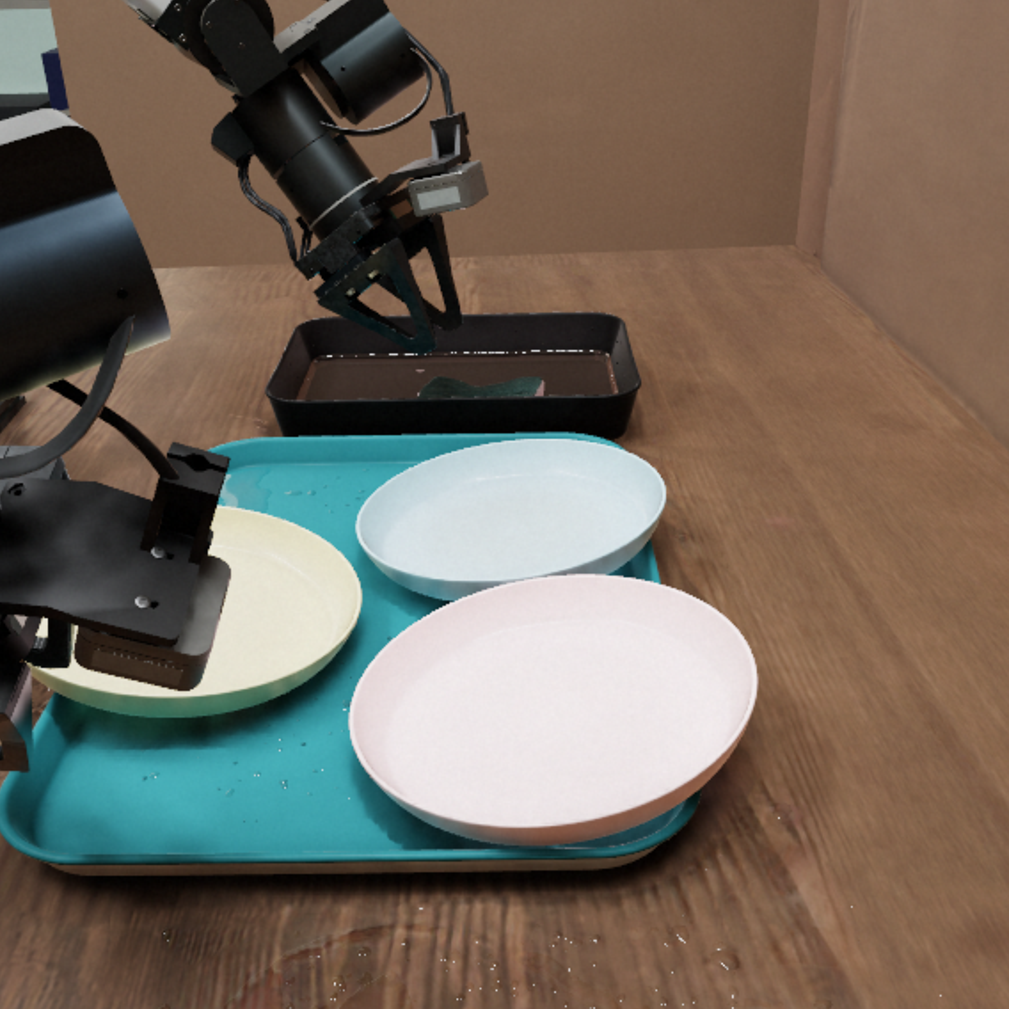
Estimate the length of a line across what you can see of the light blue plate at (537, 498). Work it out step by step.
True span: about 18.5 cm
Edge pixels: (359, 542), (666, 488)
Apparent span = sqrt((666 - 359)^2 + (542 - 488)^2) = 312 px
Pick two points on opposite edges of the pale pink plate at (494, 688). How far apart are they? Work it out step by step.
True span: about 18.2 cm
Edge pixels: (349, 710), (753, 710)
Apparent span = 753 - 349 = 404 px
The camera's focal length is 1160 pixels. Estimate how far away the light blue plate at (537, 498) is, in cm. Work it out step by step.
Distance = focal length * true span / apparent span = 1160 * 18.5 / 312 = 68.8 cm
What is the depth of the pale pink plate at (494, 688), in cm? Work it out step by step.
Distance = focal length * true span / apparent span = 1160 * 18.2 / 404 = 52.3 cm
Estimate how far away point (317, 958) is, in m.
0.434
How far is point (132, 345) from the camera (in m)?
0.347
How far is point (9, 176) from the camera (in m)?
0.314
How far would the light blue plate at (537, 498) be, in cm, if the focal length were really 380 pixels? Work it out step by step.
Distance = focal length * true span / apparent span = 380 * 18.5 / 312 = 22.5 cm
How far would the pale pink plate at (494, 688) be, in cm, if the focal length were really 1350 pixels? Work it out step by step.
Distance = focal length * true span / apparent span = 1350 * 18.2 / 404 = 60.8 cm
